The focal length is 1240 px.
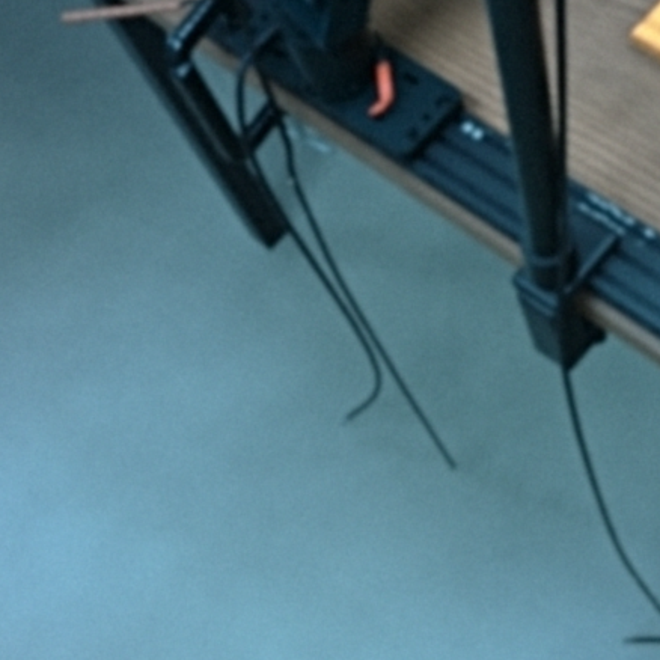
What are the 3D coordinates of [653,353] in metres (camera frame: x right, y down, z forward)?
(0.226, 0.015, 0.848)

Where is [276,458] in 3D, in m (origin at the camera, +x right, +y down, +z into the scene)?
(-0.074, 0.181, 1.740)

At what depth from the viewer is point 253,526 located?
170.1 centimetres

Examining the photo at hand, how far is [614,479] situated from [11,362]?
940mm

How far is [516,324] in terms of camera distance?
1.725 meters

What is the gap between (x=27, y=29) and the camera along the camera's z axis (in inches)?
89.65

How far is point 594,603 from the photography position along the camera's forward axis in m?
1.506

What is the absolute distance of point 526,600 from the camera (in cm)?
153.5

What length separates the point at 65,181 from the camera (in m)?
2.091

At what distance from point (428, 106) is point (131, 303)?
3.486 ft

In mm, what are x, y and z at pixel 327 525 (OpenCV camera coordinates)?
(-3, 264, 1669)

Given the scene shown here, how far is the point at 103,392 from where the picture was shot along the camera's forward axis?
1.879 meters

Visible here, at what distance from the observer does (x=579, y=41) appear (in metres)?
0.982

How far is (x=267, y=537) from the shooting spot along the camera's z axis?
1.688m
